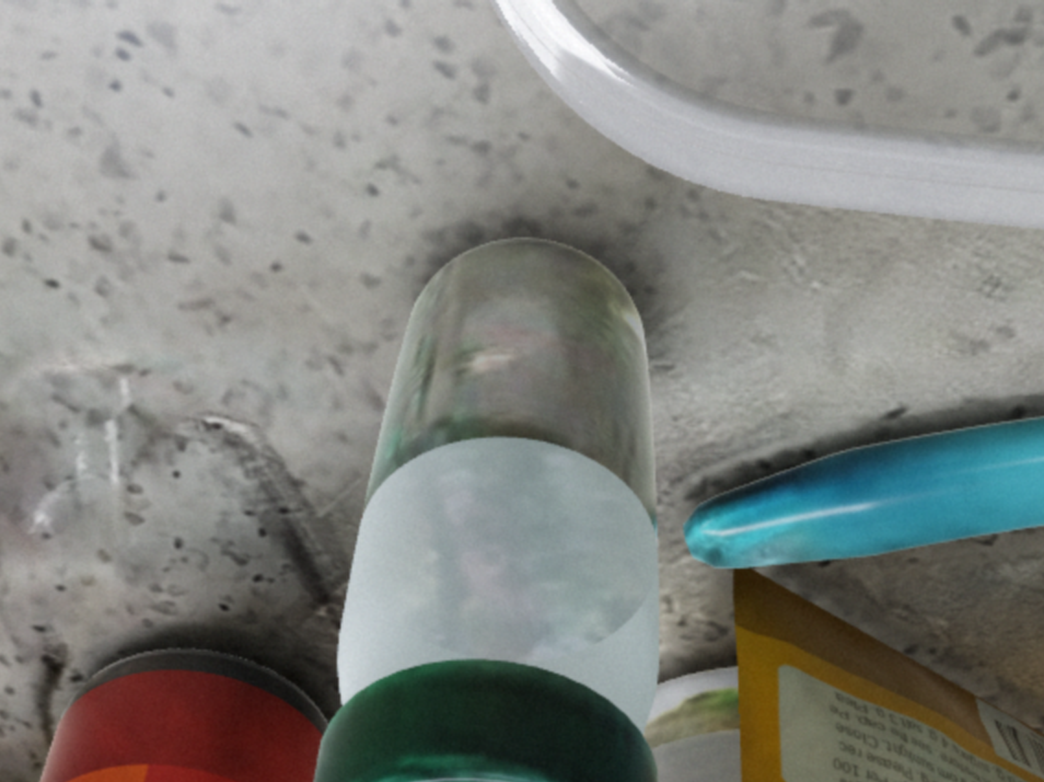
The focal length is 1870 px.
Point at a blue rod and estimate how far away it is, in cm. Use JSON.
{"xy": [835, 521], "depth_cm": 31.0}
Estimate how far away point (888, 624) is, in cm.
34.3
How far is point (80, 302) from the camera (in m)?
0.302
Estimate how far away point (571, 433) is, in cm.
24.9
